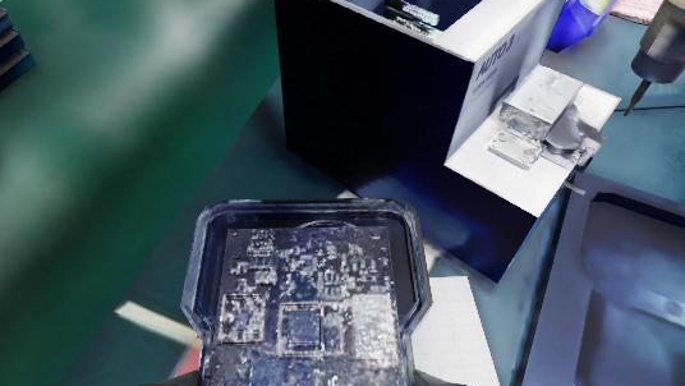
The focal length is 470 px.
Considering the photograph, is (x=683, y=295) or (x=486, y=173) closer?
(x=486, y=173)

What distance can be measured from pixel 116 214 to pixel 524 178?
0.270m

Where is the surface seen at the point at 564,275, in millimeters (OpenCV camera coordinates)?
(134, 50, 285)

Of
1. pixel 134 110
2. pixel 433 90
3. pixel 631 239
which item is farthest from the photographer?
pixel 134 110

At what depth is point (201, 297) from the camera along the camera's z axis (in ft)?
0.661

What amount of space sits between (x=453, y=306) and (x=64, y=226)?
0.879ft

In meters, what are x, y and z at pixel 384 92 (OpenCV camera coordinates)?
(0.022, -0.054, 0.255)

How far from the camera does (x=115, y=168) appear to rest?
0.355 meters

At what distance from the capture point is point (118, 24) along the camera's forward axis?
0.476 m

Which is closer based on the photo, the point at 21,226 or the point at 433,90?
the point at 433,90

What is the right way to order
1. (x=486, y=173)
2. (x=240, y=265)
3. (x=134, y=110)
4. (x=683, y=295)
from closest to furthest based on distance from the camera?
(x=240, y=265)
(x=486, y=173)
(x=683, y=295)
(x=134, y=110)

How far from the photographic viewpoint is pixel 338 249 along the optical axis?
0.214 metres

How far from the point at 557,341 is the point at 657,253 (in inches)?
4.26

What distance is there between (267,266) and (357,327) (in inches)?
1.88

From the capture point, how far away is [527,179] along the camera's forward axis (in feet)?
0.832

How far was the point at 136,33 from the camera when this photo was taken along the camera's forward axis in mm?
466

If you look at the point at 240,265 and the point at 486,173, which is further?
the point at 486,173

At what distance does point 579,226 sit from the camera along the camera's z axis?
0.308 metres

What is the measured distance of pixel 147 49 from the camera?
0.451m

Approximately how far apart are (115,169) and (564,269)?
32.3 centimetres

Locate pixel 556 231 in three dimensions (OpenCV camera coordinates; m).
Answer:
(0.144, 0.026, 0.320)

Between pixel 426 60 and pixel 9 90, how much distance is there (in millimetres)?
385

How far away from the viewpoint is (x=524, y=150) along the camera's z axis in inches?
10.31
